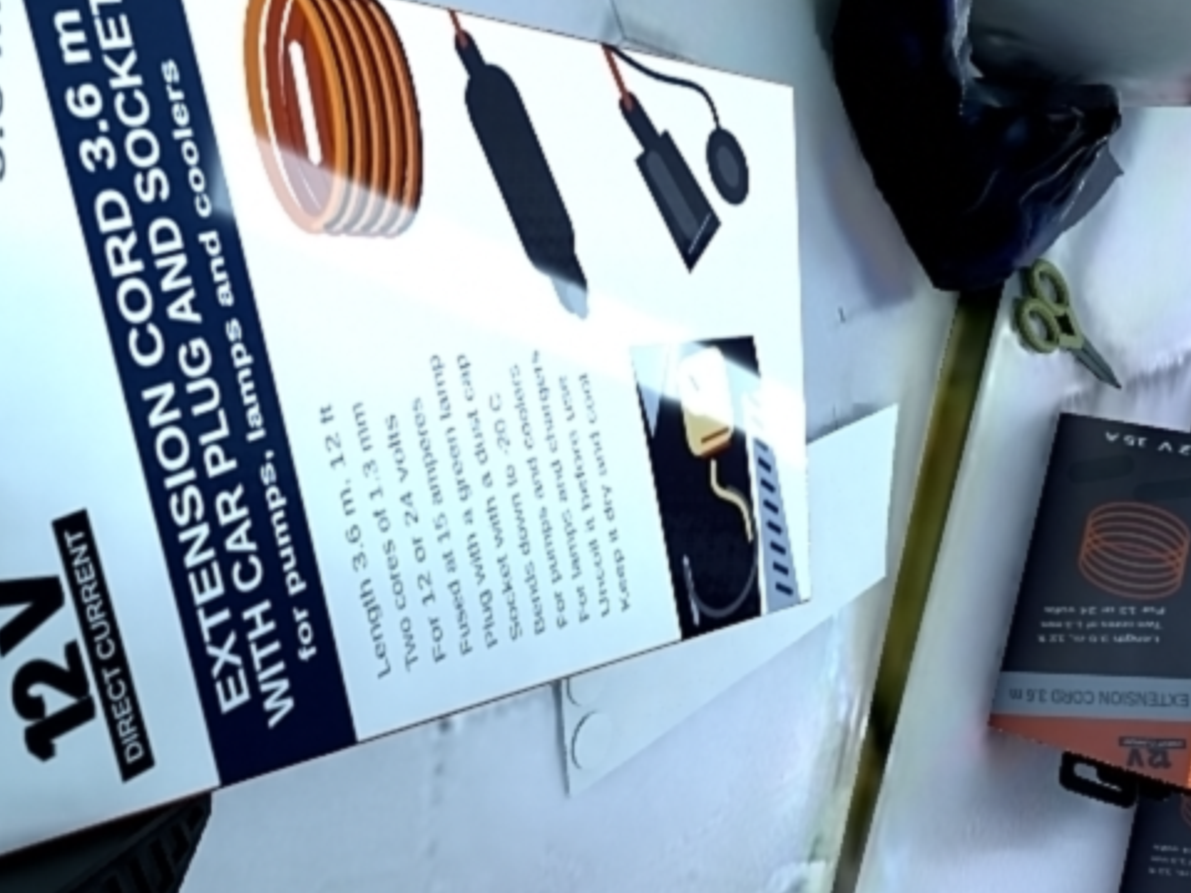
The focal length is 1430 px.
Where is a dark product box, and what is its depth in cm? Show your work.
Position in the image: (1080, 645)
Edge pixels: (1094, 798), (1169, 430)
Size in pixels = √((1169 - 1094)² + (798 - 430)²) = 376 px
Actual size ≈ 18.3 cm
Distance = focal length × actual size / size in pixels = 1430 × 18.3 / 376 = 69.6 cm
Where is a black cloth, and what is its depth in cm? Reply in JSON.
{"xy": [898, 63], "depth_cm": 57.4}
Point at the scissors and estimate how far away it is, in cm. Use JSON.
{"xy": [1077, 349], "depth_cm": 73.9}
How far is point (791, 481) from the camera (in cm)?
27.4
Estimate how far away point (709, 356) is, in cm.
25.3
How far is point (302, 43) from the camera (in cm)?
18.4
